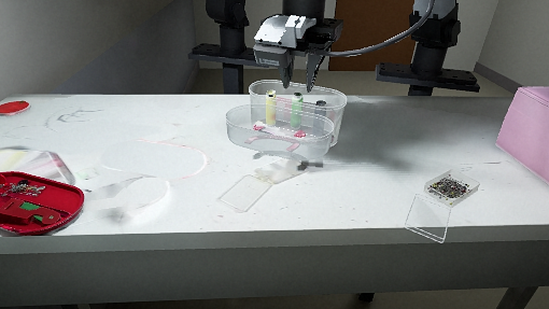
The round red disc near [20, 106] — depth? (Unit: m)
=> 0.554
Which one is more in the foreground, the clear square container lid near [422, 222] or the surface at [176, 297]?
=> clear square container lid near [422, 222]
The surface at [546, 103] nearer to the lens than the surface at [115, 56]?
=> Yes
Would the surface at [159, 88] be farther from the viewpoint than the clear plastic container near [279, 138]?
=> Yes
The surface at [433, 61] vs the surface at [101, 69], which is nearer the lens?
=> surface at [433, 61]
What is the depth value of the surface at [539, 159]? (Unit: m)
=> 0.439
